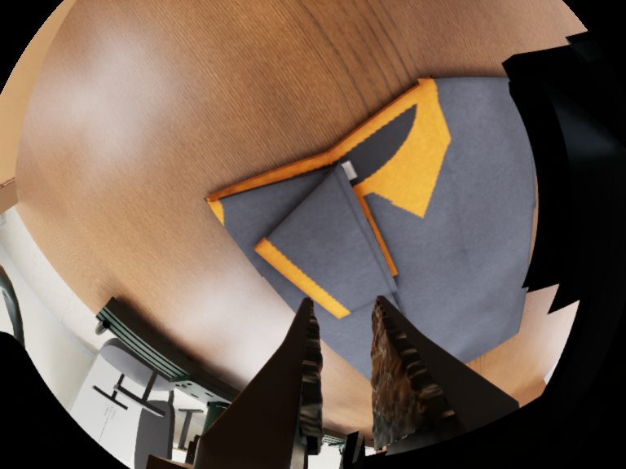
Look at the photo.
- quick q: pixel [326, 321] under 10 inches from the cam? Return a boolean.
- true
- Pixel [253, 349] and pixel [308, 394]: which of them is farther from the lens?
- pixel [253, 349]
- From this vantage point, how far off is pixel [169, 361] (inches)? A rough figure will do.
- 9 inches
- Let me know the depth of pixel [160, 346]. (Unit: inches) A rough figure will do.
- 9 inches
- Pixel [147, 227] — depth (inches)? A rough figure will do.
- 7 inches
